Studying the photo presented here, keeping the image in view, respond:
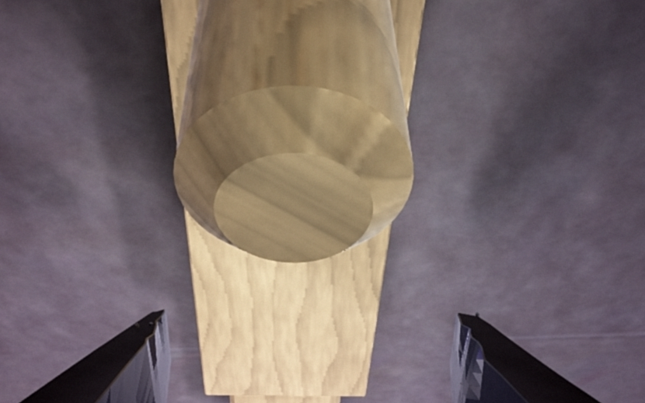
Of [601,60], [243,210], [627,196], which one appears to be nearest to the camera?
[243,210]

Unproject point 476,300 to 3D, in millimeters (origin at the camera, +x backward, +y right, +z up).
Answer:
(-164, 31, -20)

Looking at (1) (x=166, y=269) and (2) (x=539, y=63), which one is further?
(1) (x=166, y=269)

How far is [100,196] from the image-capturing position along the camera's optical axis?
14.1 centimetres

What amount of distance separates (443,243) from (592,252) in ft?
0.093

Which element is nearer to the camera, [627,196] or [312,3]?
[312,3]

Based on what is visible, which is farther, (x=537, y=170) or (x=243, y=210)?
(x=537, y=170)

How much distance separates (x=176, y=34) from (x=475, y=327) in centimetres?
6.6

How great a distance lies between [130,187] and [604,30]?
7.9cm

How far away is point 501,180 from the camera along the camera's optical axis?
140 millimetres

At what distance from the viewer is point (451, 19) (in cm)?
11.7

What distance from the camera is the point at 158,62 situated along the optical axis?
0.121 m

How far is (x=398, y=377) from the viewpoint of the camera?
184mm

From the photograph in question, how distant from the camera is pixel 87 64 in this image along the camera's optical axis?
0.121 meters

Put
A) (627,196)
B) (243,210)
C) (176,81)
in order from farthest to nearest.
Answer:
(627,196), (176,81), (243,210)

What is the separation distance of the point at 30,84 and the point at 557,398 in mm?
87

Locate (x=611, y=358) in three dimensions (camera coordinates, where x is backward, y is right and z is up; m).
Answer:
(-0.180, 0.063, -0.034)

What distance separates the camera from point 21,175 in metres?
0.137

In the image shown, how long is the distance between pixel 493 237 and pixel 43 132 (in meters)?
0.080

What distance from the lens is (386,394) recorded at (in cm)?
18.9

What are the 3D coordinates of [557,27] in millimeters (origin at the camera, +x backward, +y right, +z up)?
(-118, 34, 25)

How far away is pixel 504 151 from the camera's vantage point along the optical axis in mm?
135

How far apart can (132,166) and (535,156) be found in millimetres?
67
